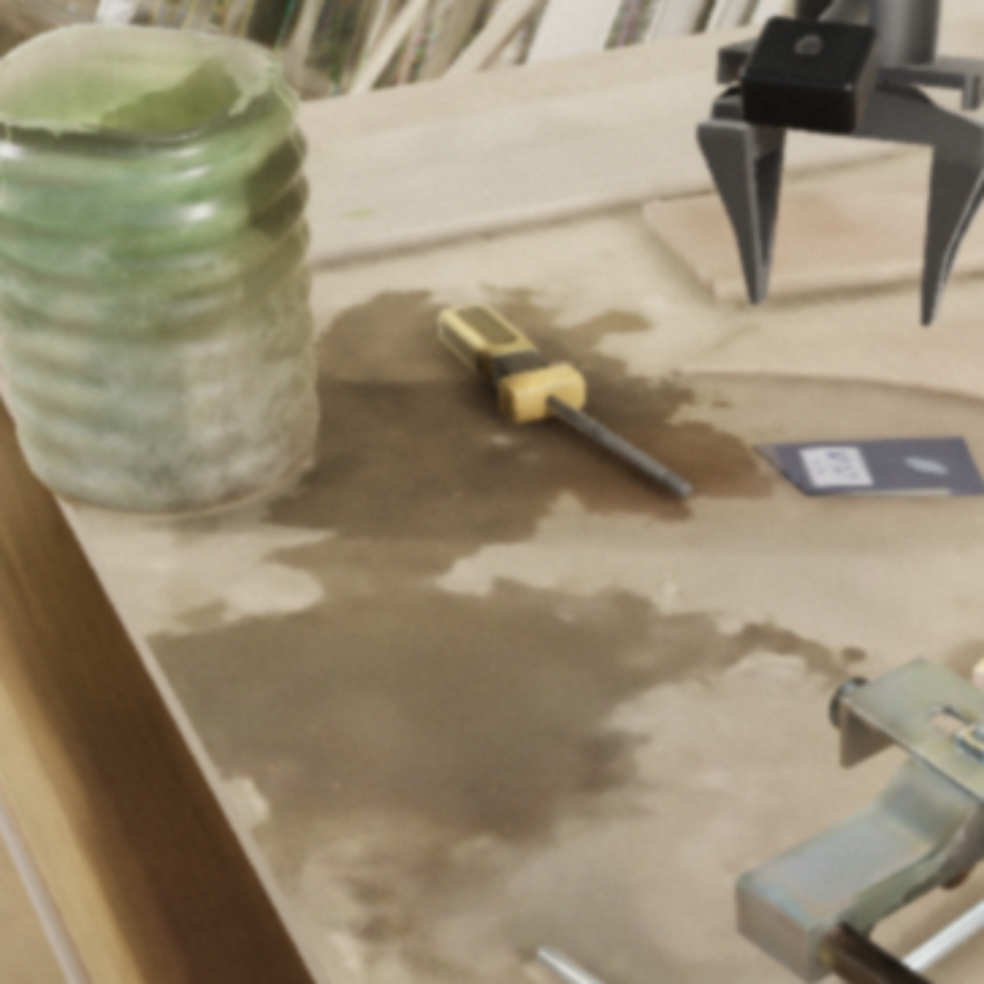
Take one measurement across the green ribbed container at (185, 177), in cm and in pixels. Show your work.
True size: about 23.3 cm
Edges: (131, 24), (151, 520)
Apparent size = sqrt((151 - 131)^2 + (520 - 24)^2) = 496 px
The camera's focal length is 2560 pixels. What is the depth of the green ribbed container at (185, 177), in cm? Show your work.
Depth = focal length * true size / apparent size = 2560 * 23.3 / 496 = 120.3 cm
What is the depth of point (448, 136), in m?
1.556
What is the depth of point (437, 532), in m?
1.170
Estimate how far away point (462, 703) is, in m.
1.051
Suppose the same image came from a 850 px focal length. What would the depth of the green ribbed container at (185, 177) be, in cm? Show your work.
Depth = focal length * true size / apparent size = 850 * 23.3 / 496 = 39.9 cm
